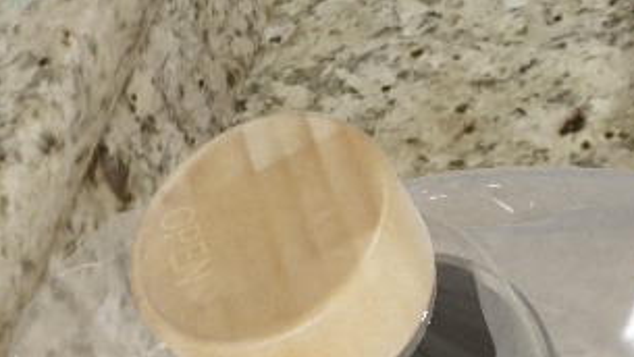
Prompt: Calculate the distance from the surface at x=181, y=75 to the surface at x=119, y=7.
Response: 6.1 centimetres.

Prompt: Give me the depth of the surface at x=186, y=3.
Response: 54.2 centimetres.

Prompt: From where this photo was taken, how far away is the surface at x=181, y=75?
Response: 53.8 centimetres.

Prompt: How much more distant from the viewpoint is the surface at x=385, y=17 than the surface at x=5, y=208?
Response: 14.8 centimetres.

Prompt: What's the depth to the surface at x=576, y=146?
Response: 49.2 centimetres.

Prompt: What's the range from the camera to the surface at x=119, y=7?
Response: 48.4 centimetres.

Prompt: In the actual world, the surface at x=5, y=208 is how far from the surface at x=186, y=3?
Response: 15.0 centimetres.

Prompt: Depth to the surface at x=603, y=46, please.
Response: 51.7 centimetres.

